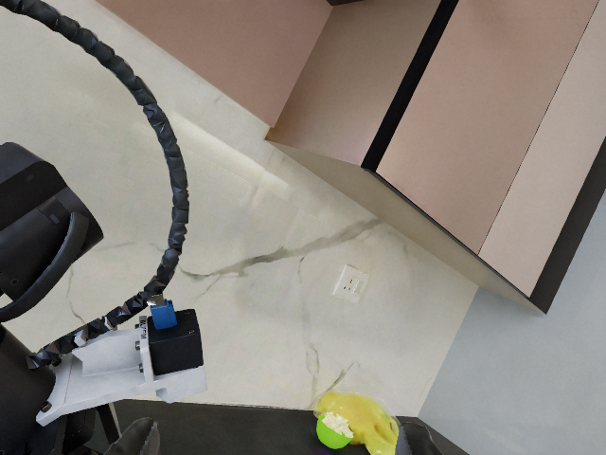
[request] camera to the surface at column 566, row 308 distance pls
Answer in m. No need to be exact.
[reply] 1.60 meters.
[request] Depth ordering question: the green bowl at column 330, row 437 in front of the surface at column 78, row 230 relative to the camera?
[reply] No.
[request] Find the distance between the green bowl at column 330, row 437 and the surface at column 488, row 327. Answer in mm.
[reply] 926 millimeters.
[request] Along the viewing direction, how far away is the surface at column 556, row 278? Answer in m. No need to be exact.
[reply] 1.58 meters.
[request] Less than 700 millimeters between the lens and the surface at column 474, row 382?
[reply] No.
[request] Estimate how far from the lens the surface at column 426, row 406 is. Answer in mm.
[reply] 1795 millimeters.
